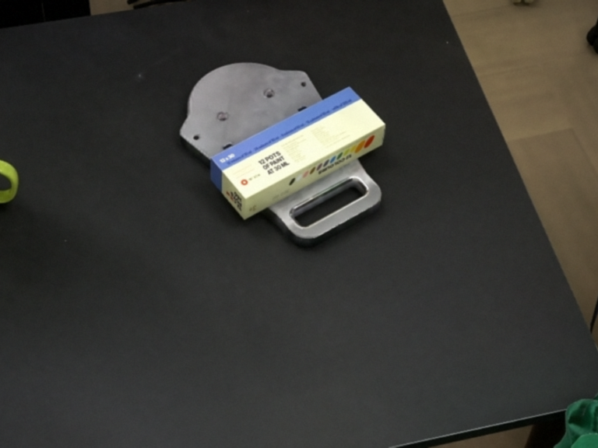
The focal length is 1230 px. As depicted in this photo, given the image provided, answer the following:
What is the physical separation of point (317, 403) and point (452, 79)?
0.509 meters

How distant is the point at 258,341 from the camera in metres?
1.375

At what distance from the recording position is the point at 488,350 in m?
1.384

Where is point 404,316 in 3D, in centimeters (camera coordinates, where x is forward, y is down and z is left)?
(140.3, 10.6, -12.0)

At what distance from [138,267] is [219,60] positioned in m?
0.337

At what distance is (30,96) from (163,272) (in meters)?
0.318

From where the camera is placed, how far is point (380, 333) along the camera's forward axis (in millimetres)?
1389

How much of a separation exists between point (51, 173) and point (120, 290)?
7.48 inches

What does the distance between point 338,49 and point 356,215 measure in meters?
0.286

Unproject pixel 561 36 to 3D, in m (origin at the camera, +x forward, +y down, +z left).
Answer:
(2.729, -0.416, -0.581)

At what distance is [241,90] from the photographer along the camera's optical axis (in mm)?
1559

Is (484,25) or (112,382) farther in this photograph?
(484,25)

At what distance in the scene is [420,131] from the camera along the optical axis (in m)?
1.562

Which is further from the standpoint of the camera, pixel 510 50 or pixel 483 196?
pixel 510 50

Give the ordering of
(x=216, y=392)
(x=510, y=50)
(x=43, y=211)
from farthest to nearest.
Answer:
(x=510, y=50) → (x=43, y=211) → (x=216, y=392)

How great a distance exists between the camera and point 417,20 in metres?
1.675

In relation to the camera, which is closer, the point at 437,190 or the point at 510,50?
the point at 437,190

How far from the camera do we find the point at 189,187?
4.900ft

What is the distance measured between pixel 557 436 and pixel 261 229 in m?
0.422

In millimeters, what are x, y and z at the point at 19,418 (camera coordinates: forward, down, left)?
(1307, 207, 296)

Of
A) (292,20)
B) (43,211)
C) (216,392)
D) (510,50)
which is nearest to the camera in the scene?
(216,392)

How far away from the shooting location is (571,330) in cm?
140.4

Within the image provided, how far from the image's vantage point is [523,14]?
2762mm
